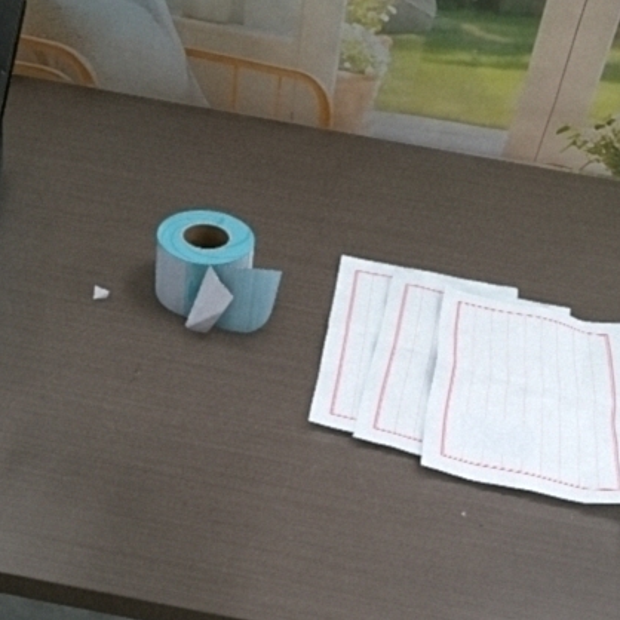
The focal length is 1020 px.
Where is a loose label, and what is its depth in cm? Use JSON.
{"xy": [218, 297], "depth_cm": 87.7}
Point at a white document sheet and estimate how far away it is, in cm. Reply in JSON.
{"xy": [552, 413], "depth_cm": 87.1}
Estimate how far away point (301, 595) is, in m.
0.71
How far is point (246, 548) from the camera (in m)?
0.73
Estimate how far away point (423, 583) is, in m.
0.73
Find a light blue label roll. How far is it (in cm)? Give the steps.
Position in the image: (217, 246)
Edges: (157, 252), (277, 286)
Size in the image = sqrt((277 - 157)**2 + (286 - 252)**2) = 125 px
Physical size ~ 11.0 cm
Depth = focal length * physical size / size in the image = 1020 * 11.0 / 125 = 89.8 cm
